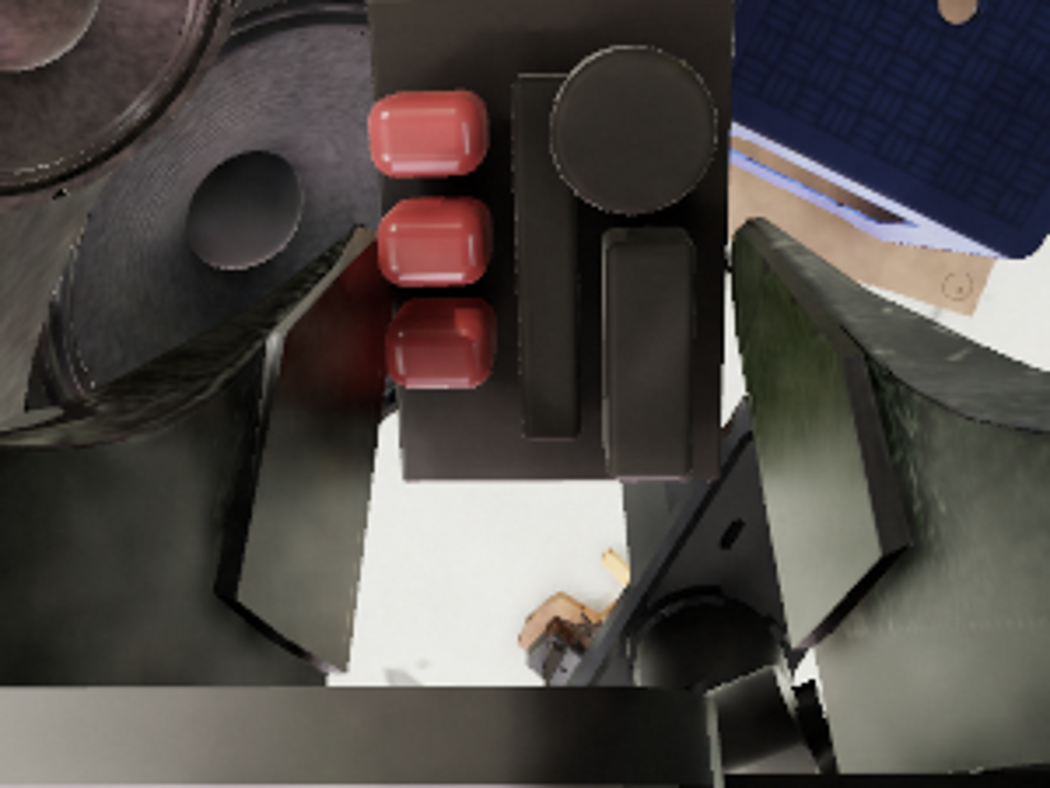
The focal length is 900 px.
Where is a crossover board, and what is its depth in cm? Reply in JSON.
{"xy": [498, 218], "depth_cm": 15.1}
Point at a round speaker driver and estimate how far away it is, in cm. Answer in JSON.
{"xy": [61, 33], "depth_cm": 34.6}
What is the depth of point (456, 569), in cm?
102.8
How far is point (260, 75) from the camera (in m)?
0.65
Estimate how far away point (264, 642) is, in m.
0.10
